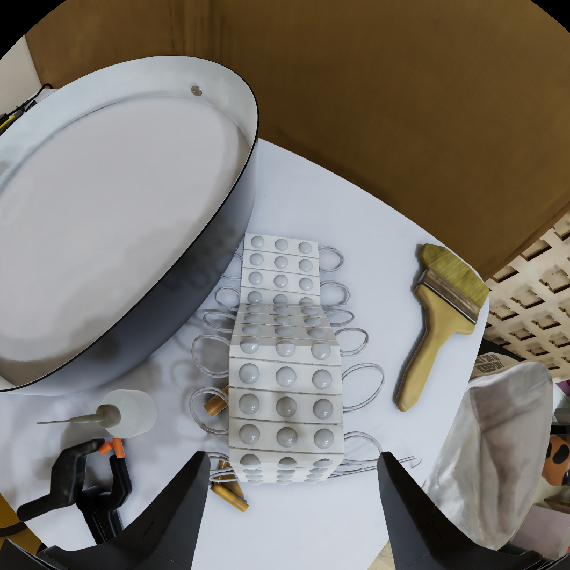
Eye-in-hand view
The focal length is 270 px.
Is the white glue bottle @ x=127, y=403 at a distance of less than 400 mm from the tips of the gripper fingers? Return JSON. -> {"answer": true}
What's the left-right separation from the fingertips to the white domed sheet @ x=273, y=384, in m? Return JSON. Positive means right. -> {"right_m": -0.015}
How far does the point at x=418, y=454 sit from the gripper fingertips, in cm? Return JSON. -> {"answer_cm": 20.3}
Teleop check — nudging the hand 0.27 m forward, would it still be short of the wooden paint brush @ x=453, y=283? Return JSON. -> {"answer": false}
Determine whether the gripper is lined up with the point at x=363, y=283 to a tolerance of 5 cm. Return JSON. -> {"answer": false}
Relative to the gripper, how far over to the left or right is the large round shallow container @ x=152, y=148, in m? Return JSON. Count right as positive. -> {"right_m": -0.199}
